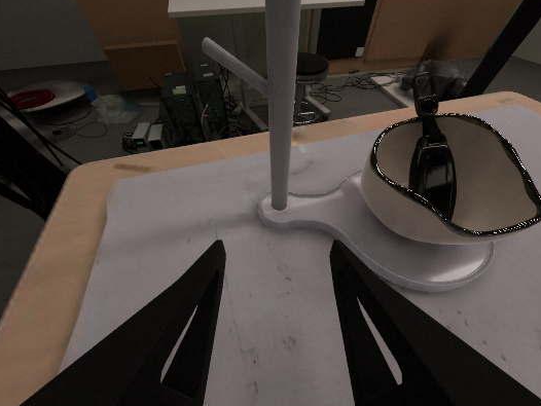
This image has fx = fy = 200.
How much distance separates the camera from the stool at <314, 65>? Close to 124.8 centimetres.
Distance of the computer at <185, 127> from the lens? Maybe 129.0 centimetres.
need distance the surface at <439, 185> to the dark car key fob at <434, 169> It's about 1.7 centimetres.
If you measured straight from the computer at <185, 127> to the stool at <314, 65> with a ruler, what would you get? Straight line: 87.4 centimetres.
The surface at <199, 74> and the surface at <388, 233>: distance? roughly 151.2 centimetres
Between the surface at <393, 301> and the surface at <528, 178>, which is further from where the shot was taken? Farther: the surface at <528, 178>
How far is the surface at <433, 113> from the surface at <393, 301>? Roughly 21.7 centimetres.
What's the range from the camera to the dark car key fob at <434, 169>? That's 18.9 centimetres.
